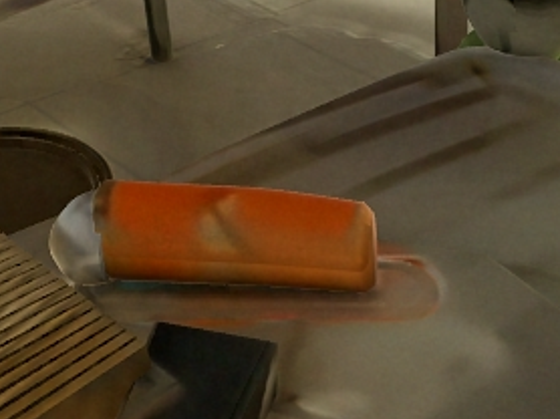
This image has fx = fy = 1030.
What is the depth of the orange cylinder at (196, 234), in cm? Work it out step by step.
Physical span: about 11.4 cm
Endpoints: (94, 229), (376, 243)
Span in pixels = sqrt((376 - 94)^2 + (243 - 229)^2) = 282 px
Depth = focal length * physical span / span in pixels = 1030 * 11.4 / 282 = 41.6 cm
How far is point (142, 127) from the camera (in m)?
1.02
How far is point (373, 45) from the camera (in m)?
1.18
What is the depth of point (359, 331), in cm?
41.4
